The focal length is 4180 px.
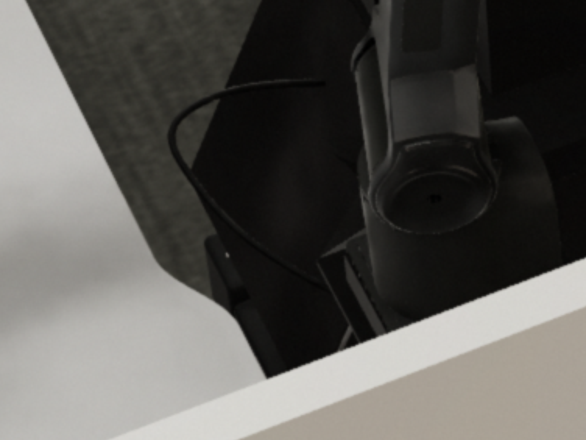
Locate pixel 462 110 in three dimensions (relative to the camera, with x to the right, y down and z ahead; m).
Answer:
(0.081, -0.053, 2.010)

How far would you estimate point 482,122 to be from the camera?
2.057m

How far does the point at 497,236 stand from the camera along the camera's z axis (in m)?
2.109

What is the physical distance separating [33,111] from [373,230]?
0.902ft

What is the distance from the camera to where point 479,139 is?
201.4 centimetres

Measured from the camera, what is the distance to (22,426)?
2.172 m

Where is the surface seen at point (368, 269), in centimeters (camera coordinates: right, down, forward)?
(3.9, 2.5, 217.1)

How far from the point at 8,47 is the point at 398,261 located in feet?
1.078

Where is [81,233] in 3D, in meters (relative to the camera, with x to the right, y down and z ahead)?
(-0.114, 0.007, 2.247)

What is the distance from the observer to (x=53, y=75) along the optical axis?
7.599 feet

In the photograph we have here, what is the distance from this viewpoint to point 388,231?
2.093 meters

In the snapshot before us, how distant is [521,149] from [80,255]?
270 mm

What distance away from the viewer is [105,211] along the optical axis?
2.255 meters

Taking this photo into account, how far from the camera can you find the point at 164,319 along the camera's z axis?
2.208 metres

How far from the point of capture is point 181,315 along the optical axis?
86.92 inches
